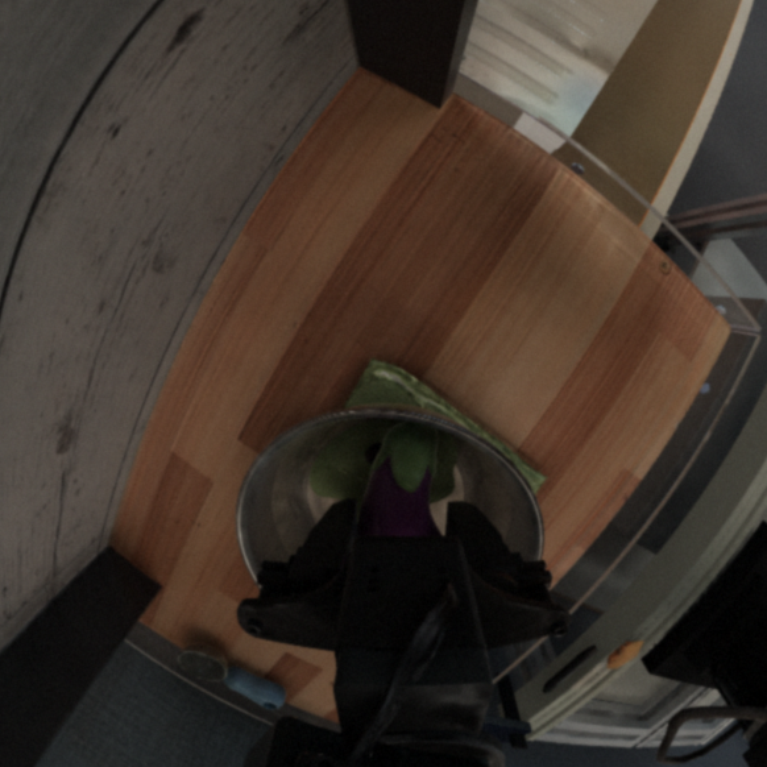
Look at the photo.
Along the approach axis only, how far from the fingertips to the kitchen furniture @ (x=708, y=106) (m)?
Roughly 0.111 meters ahead of the tips.
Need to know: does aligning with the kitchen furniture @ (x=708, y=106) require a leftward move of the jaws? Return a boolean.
False
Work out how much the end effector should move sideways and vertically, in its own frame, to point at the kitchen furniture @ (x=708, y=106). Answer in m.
It's 0.260 meters right and 0.274 meters up.
